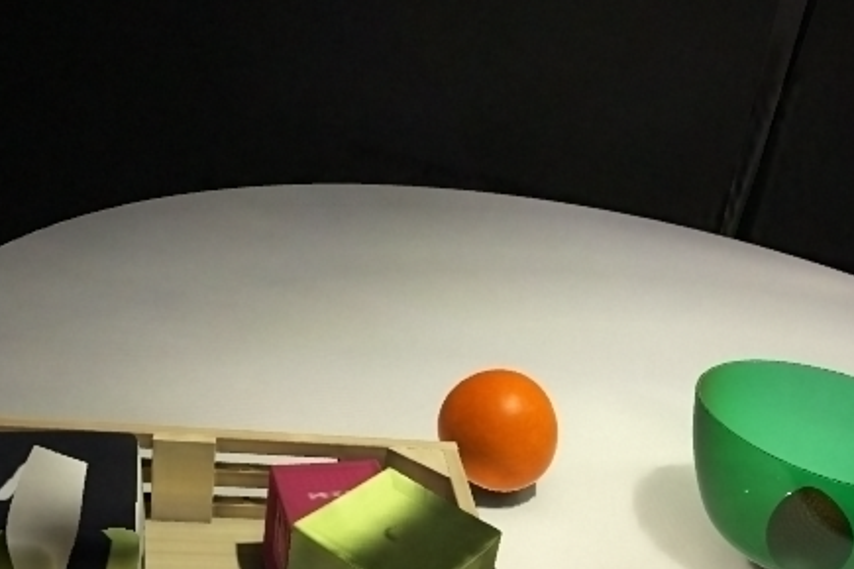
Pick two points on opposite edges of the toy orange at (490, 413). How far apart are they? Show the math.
True size ≈ 7.1 cm
Edges: (465, 378), (537, 479)
Apparent size = sqrt((537 - 465)^2 + (479 - 378)^2) = 124 px
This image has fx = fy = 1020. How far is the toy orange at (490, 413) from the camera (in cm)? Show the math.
Distance from the camera = focal length * true size / apparent size = 1020 * 7.1 / 124 = 58.4 cm
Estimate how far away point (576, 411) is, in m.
0.715
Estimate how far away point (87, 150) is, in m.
1.286
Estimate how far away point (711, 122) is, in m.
1.405
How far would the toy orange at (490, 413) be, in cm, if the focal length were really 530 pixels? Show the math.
Distance from the camera = focal length * true size / apparent size = 530 * 7.1 / 124 = 30.3 cm
